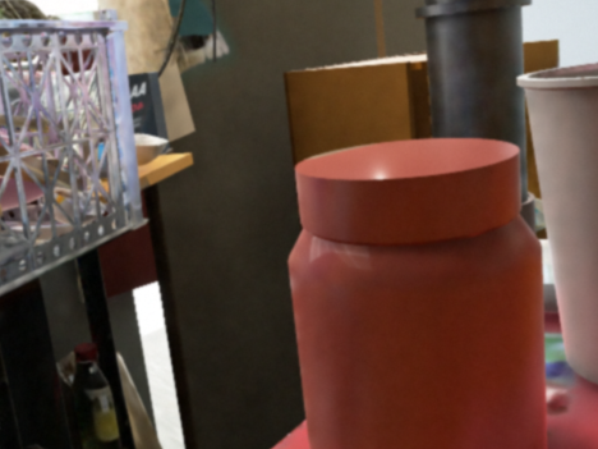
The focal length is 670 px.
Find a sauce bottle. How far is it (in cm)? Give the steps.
Pixel: (91, 435)
Opposite edges: (72, 414), (114, 408)
Span in pixels = √((114 - 72)² + (414 - 408)²) = 42 px
Real span ≈ 5.6 cm
Depth = focal length · real span / span in pixels = 670 · 5.6 / 42 = 89.3 cm
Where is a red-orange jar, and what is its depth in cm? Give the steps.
Pixel: (455, 316)
Opposite edges: (296, 330), (544, 324)
Span in pixels = √((544 - 296)² + (330 - 324)²) = 248 px
Real span ≈ 5.3 cm
Depth = focal length · real span / span in pixels = 670 · 5.3 / 248 = 14.3 cm
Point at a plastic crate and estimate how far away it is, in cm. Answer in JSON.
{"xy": [115, 85], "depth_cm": 63.5}
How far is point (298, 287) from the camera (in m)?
0.150
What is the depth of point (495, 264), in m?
0.134
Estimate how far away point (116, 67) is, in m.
0.635
